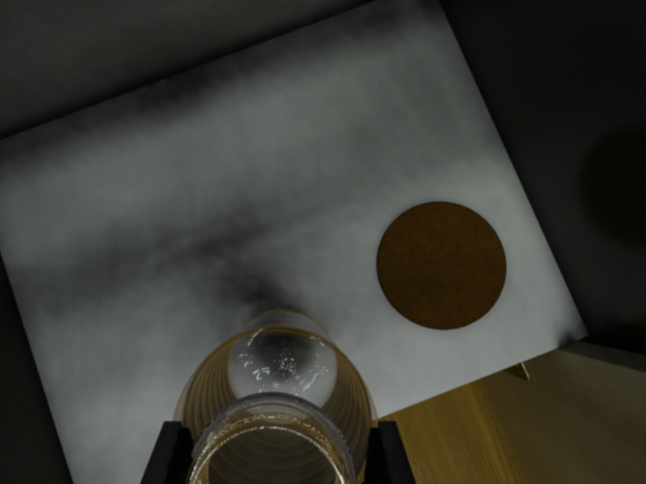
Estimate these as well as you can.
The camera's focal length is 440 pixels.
Depth reading at the brown round coaster near <462, 283>? Round it.
31 centimetres
Estimate, in the real 3D scene, the distance from the brown round coaster near <462, 283> to pixel <446, 380>. Round it.
7 centimetres
Find the depth of pixel <67, 185>. Round it.
31 centimetres
